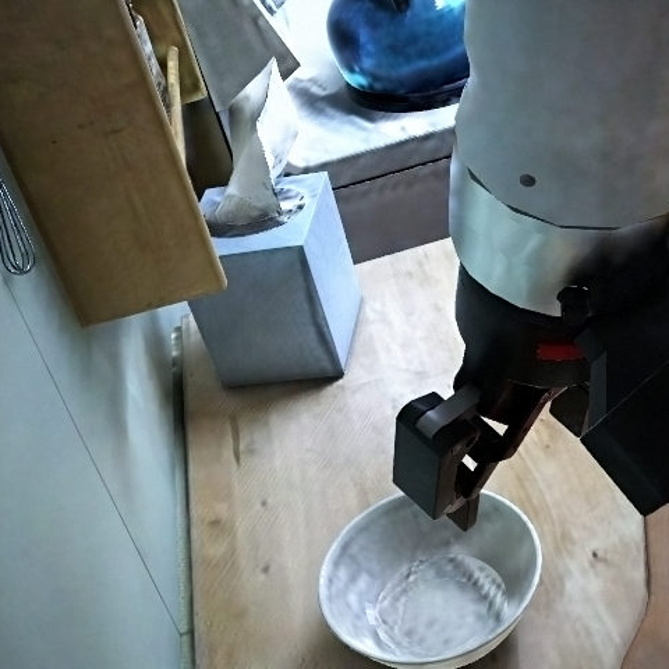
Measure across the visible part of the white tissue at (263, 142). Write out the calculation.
Real size ≈ 5.2 cm
Opposite edges: (231, 138), (292, 146)
Size in pixels = sqrt((292 - 231)^2 + (146 - 138)^2) = 62 px
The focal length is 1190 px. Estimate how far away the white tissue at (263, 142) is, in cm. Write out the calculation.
Depth = focal length * real size / size in pixels = 1190 * 5.2 / 62 = 99.8 cm
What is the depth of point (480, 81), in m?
0.37
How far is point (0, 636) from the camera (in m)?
0.50
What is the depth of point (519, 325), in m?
0.44
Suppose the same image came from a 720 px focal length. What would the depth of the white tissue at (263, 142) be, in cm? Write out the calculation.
Depth = focal length * real size / size in pixels = 720 * 5.2 / 62 = 60.4 cm
